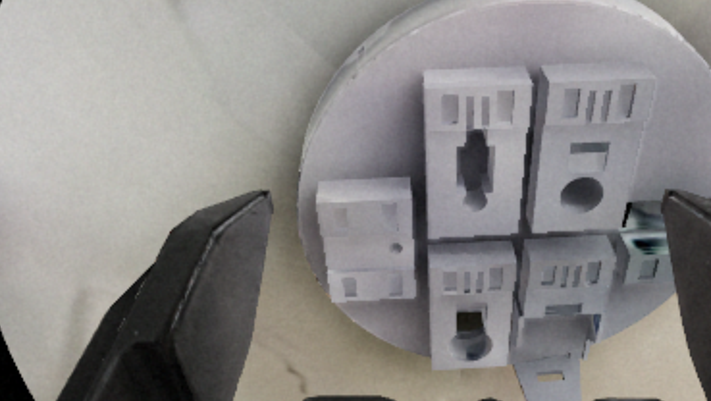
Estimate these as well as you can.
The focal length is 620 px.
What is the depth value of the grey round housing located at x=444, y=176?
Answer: The grey round housing located at x=444, y=176 is at a depth of 5.1 inches.
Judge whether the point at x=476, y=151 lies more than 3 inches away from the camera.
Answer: yes
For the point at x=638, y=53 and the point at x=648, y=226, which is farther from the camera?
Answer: Checking the point at x=638, y=53 against the point at x=648, y=226, the farther from the camera turns out to be the point at x=648, y=226.
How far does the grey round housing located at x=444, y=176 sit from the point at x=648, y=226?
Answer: In the real scene, the point at x=648, y=226 and the grey round housing located at x=444, y=176 are separated by 2.2 inches, point to point.
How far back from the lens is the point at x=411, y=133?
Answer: Seen from the camera, the point at x=411, y=133 lies at a depth of 5.2 inches.
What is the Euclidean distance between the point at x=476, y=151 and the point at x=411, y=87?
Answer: The estimated distance from the point at x=411, y=87 to the point at x=476, y=151 is 0.8 inches.
